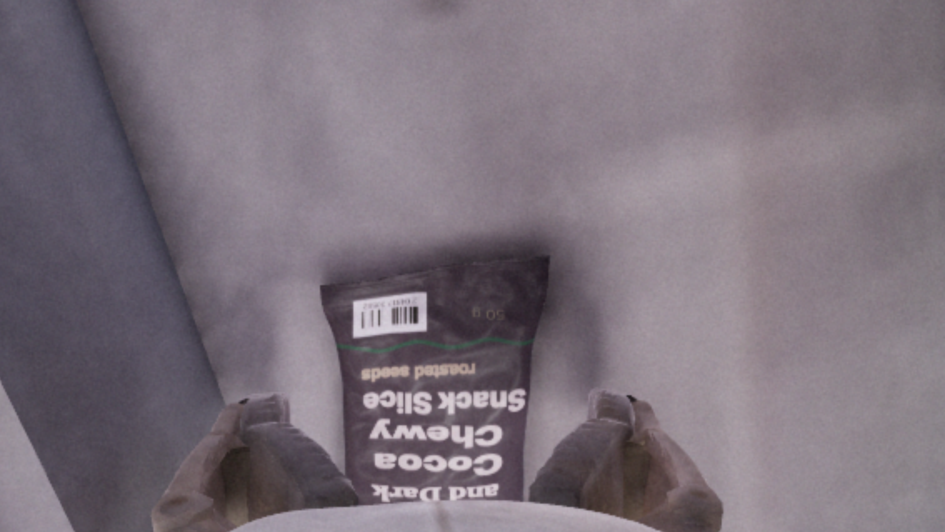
Compute the up-down displacement of point 875,339 from the gripper's pointing axis in the gripper frame. (Unit: cm) Positive means up.
=> 2
Please estimate how far point 875,339 lies ahead of the gripper tips along its pointing axis. (Unit: cm)
=> 1
Aligning with point 657,227. Lateral correction? Vertical correction? (Unit: cm) Positive means right and up.
=> [6, 6]
Relative to where the hand is now, is point 875,339 left or right?
=> right
